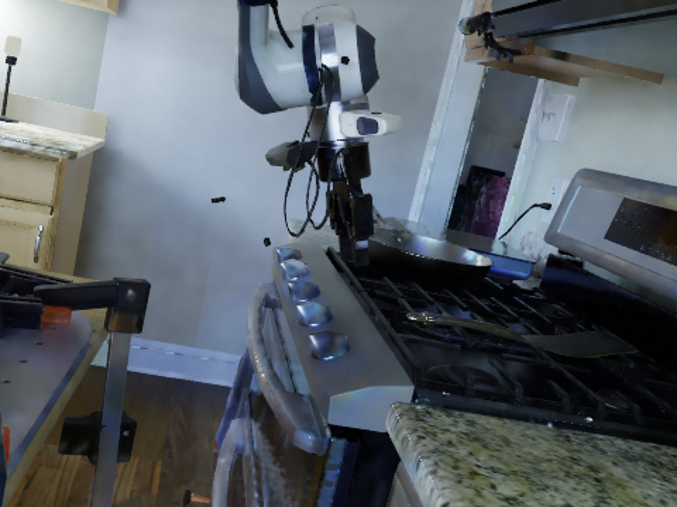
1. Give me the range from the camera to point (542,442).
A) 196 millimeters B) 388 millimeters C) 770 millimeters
C
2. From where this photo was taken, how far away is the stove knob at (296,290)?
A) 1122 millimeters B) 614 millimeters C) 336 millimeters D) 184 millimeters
A
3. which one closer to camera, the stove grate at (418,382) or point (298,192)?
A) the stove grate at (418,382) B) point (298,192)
A
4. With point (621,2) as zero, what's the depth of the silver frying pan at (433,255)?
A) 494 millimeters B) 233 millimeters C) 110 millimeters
A
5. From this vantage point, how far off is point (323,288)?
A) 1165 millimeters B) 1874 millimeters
A
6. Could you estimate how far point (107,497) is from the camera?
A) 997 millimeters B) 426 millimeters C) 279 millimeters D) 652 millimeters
D
